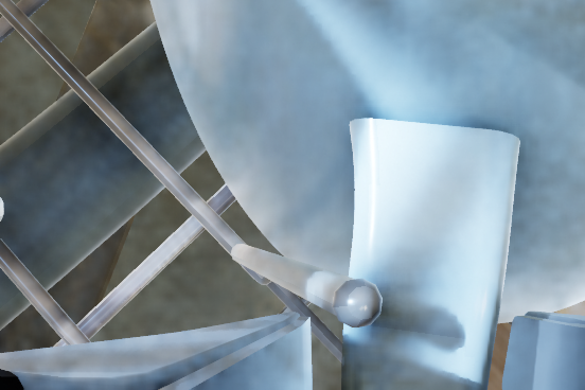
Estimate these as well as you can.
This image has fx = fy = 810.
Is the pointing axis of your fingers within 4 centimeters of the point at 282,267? Yes
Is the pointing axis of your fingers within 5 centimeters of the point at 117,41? No
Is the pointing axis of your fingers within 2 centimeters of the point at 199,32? No
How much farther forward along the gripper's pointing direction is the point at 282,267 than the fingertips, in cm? 0.5 centimeters
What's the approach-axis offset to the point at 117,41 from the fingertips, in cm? 19.0 centimeters
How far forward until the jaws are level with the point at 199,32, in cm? 1.3 centimeters
